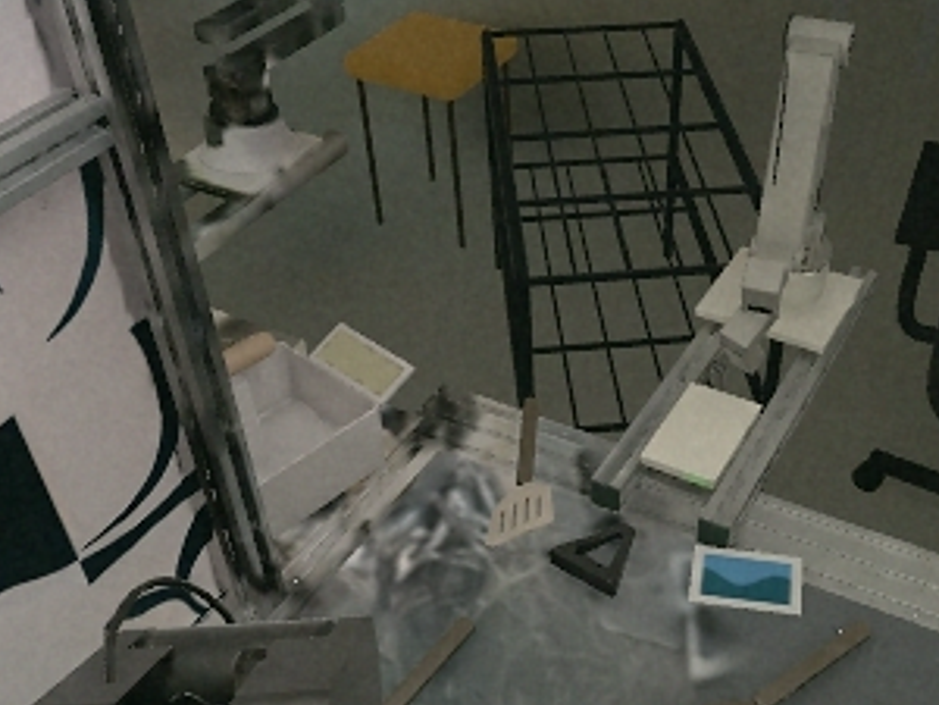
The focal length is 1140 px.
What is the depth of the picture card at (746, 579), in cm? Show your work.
Physical size ≈ 9.4 cm
Opposite edges: (691, 573), (800, 586)
Size in the image = sqrt((800 - 691)^2 + (586 - 573)^2) = 110 px
Depth = focal length * physical size / size in the image = 1140 * 9.4 / 110 = 97.4 cm
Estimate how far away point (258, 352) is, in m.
1.04
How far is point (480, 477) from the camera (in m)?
1.09
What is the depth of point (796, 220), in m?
1.02
